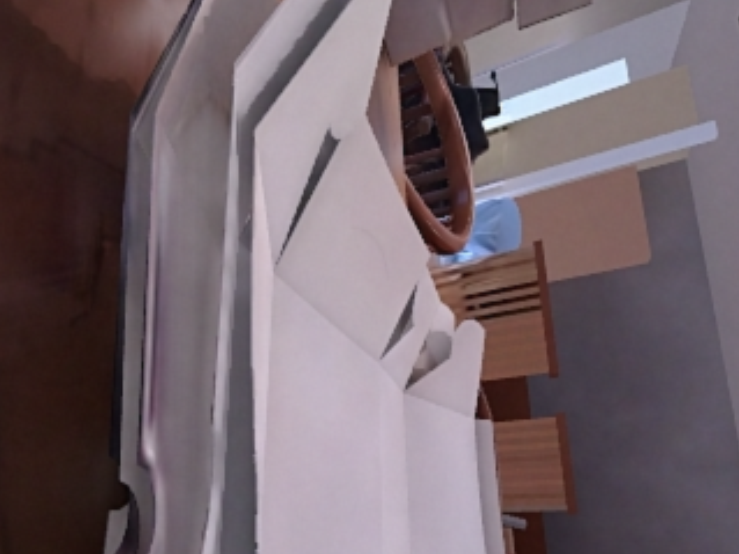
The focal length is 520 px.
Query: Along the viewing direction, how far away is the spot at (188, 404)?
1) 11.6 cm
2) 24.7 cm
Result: 1
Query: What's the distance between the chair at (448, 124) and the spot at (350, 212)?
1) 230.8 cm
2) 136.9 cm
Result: 2
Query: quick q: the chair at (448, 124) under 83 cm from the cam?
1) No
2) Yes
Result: 1
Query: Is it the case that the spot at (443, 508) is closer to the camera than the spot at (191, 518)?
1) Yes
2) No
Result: 2
